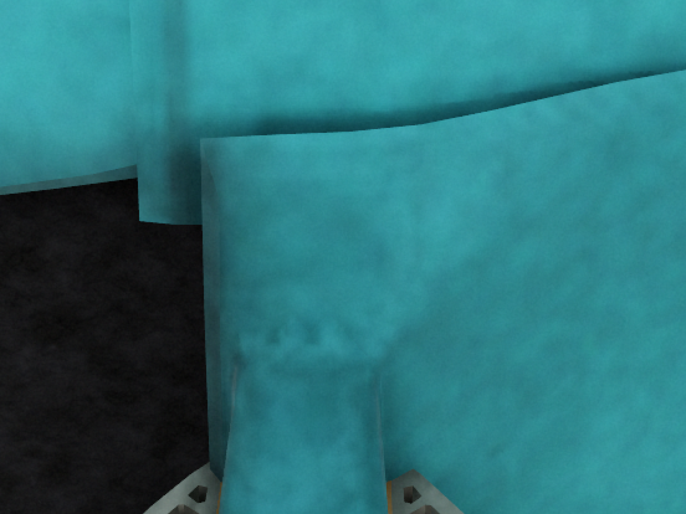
| the surface at (269, 11) distance from lens (cm) | 9.8 |
| the surface at (408, 371) depth estimate (cm) | 9.8 |
| depth at the surface at (578, 24) (cm) | 10.3 |
| viewer distance to the surface at (680, 342) (cm) | 11.4 |
